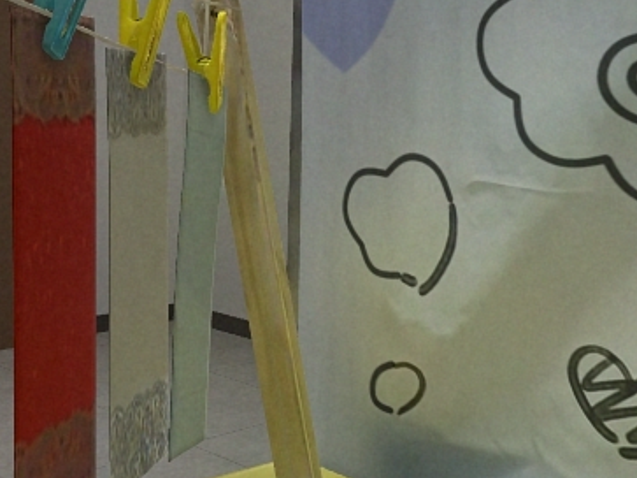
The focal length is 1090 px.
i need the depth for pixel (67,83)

The distance from the camera to pixel (67,83) is 43.9 cm.

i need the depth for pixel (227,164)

The distance from the camera to pixel (227,164) is 65.1 cm.

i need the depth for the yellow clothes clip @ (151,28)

The distance from the camera to the yellow clothes clip @ (151,28) is 49.7 cm.

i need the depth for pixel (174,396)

The distance from the camera to pixel (174,396) is 57.7 cm.

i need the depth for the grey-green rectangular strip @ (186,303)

The distance from the camera to the grey-green rectangular strip @ (186,303) is 59.1 cm.

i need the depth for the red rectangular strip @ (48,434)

The distance from the camera to the red rectangular strip @ (48,434) is 44.0 cm.

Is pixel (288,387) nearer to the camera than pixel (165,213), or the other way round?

In the depth comparison of pixel (165,213) and pixel (288,387), the closer one is pixel (165,213).

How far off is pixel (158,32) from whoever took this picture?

Looking through the camera, pixel (158,32) is about 50.6 cm away.

